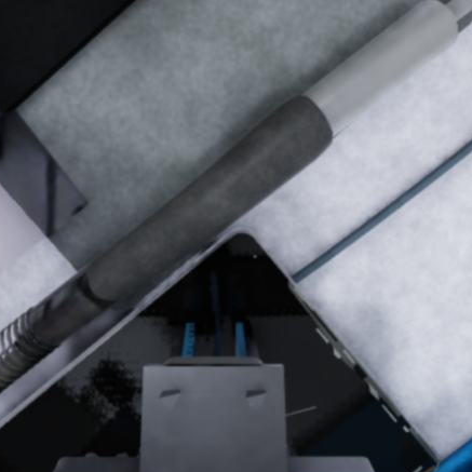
the thin blue-grey rod located at (342, 246) left-right relation to gripper: right
the point at (131, 361) lateral position vs fingertips: 4.2 cm left
tool tip to the point at (236, 132): 9.7 cm
Vertical direction from the gripper's centerline to the thin blue-grey rod located at (342, 246) in wrist view: up
